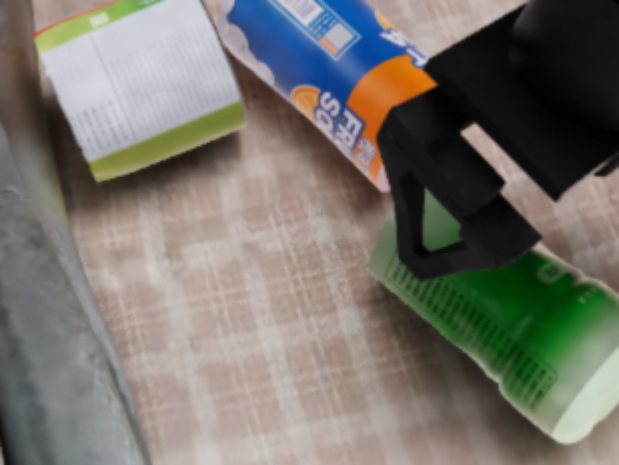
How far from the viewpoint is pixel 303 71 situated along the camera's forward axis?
1.890 ft

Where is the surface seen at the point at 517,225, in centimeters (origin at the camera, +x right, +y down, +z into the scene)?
(7.3, -0.2, 42.2)

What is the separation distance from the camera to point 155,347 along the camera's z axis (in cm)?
57.7

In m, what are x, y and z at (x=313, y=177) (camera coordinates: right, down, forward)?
(0.002, -0.028, 0.612)

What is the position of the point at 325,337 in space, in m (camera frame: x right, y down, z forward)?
(0.008, 0.049, 0.578)

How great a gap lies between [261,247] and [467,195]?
0.654 feet

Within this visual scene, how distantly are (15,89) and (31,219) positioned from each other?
8.0 centimetres

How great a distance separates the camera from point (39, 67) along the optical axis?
64.2cm

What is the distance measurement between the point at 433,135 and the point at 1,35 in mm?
277

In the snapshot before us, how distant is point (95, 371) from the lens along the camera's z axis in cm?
52.5

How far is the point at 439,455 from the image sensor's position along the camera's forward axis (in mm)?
556

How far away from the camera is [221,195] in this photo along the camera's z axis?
0.609 m

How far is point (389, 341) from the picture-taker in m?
0.577

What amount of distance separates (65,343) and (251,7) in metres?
0.182

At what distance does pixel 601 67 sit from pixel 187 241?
265 millimetres

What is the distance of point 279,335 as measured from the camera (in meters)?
0.578

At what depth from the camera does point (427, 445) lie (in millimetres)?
558
